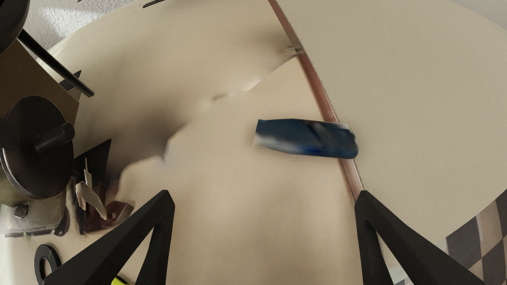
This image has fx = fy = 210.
[request] Compute the lateral displacement of the spot at pixel (x=31, y=120) from the center of the fingertips.
[reply] Left by 17.2 centimeters.
[request] Is the spot at pixel (x=265, y=137) less than 3 centimeters away from the gripper tips or not?
[reply] No.
[request] Estimate how much forward motion is left before the fingertips come level with the spot at pixel (x=279, y=143).
[reply] 5.0 centimeters.
